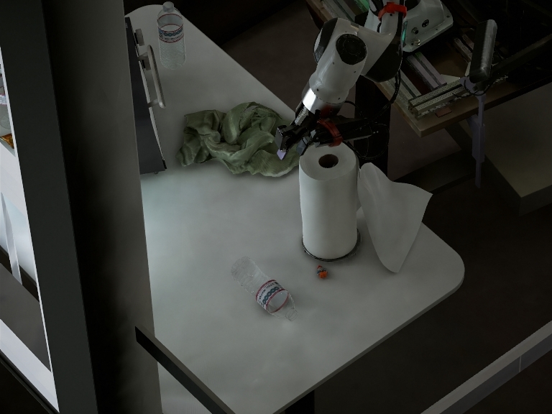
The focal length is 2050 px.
Operator: Please report the distance between the lens and the water bottle @ column 275, row 293. Measure in meters.
Robot: 4.57
Operator: I'm checking: the white paper towel roll @ column 325, row 198 further than 2.2 metres from the camera?
Robot: yes
Operator: Give the depth of pixel column 202, row 57 relative to the camera. Measure in meters.
Robot: 5.15
Operator: Could you estimate how far pixel column 134, row 111 is from the camera? Measure in meters.
Robot: 4.75
Operator: distance from camera to pixel column 169, row 6? Measure in meters.
Robot: 4.98
Operator: The water bottle @ column 275, row 293 from the white paper towel roll @ column 325, row 198, distance? Measure in meters.
Robot: 0.24
Operator: At what distance from the camera does pixel column 191, row 344 appear? Measure in meters.
Robot: 4.56
